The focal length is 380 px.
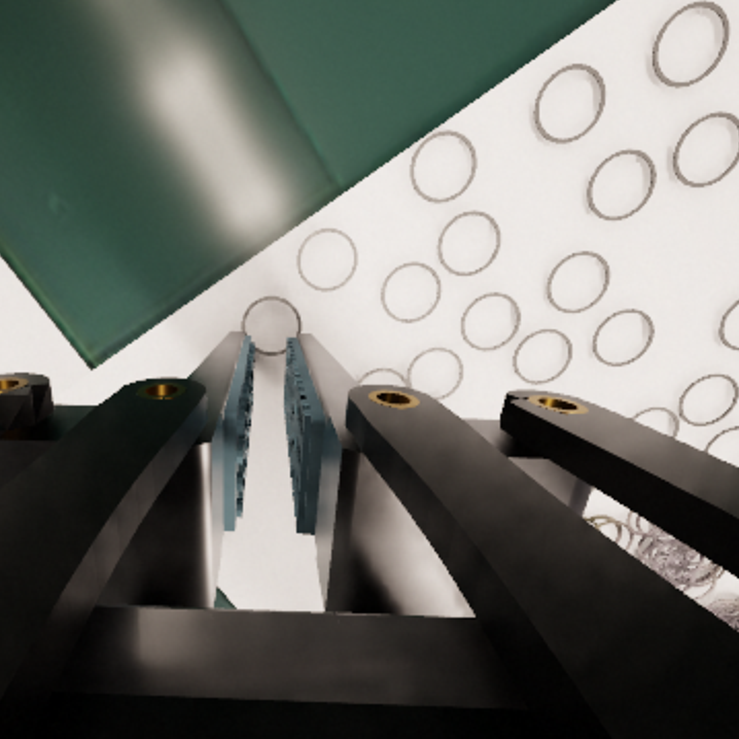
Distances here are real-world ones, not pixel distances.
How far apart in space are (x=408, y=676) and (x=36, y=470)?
29 millimetres

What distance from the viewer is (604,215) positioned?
0.133 m

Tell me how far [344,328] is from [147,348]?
6.3 cm

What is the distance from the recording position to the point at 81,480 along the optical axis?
0.023 meters

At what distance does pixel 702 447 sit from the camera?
169mm

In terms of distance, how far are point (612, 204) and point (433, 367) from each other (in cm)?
6.5

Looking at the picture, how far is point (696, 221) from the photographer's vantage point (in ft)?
0.470

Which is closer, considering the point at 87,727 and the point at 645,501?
the point at 87,727

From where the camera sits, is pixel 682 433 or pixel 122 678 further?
pixel 682 433

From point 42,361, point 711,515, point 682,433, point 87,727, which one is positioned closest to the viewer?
point 87,727

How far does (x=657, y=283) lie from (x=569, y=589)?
0.472ft

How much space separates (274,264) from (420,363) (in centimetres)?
5.6

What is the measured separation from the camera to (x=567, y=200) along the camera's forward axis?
131 mm

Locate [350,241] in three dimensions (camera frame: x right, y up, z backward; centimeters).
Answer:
(-1.0, 3.7, -11.4)

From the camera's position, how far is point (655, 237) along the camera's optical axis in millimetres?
141

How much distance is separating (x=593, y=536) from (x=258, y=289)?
102mm

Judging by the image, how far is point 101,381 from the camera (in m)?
0.104

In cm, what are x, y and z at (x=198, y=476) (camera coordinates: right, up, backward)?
(-2.1, -1.3, -4.1)

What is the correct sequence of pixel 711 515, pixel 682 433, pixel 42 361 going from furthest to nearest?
pixel 682 433, pixel 42 361, pixel 711 515

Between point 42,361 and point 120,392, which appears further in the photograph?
point 42,361

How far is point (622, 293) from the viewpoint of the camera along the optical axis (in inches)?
5.66

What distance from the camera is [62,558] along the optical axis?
0.055ft

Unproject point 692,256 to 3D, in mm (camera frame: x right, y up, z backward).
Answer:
(85, 33, -146)
